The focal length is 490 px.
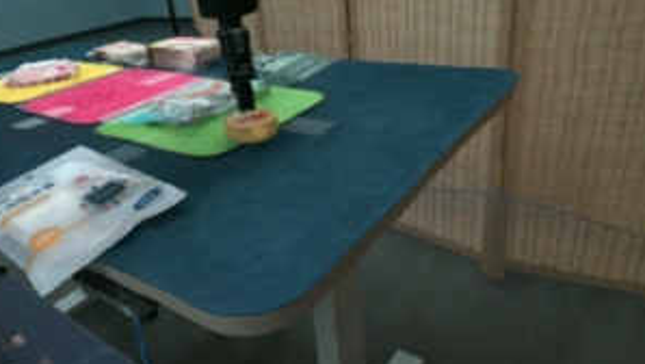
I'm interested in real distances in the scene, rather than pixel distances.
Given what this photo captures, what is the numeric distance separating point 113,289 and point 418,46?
3.679 ft

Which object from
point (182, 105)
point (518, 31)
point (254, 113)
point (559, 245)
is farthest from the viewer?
point (559, 245)

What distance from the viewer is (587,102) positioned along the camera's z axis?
118.2 cm

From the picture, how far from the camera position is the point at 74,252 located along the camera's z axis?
0.454m

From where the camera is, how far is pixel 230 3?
569 mm

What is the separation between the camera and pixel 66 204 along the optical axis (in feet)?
1.673

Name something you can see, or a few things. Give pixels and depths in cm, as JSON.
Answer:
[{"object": "round tan cylinder", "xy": [234, 122], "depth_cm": 66.7}, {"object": "yellow mat", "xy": [104, 70], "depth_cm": 115.0}, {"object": "green mat", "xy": [208, 144], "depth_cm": 67.2}, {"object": "pink mat", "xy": [137, 81], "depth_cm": 102.6}]

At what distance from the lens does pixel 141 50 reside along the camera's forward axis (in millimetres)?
1214

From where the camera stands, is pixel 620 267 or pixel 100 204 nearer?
pixel 100 204

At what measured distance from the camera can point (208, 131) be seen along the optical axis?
28.27 inches

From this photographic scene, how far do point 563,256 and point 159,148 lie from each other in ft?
3.834

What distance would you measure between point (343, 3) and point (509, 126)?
23.80 inches

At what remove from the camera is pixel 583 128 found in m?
1.211

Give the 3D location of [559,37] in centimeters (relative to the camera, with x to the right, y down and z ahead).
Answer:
(53.6, -32.8, 114.5)

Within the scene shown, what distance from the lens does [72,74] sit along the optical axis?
1.096m

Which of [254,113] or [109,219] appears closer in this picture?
[109,219]

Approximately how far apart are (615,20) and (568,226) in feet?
1.738

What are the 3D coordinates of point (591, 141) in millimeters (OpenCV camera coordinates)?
(647, -96, 1217)
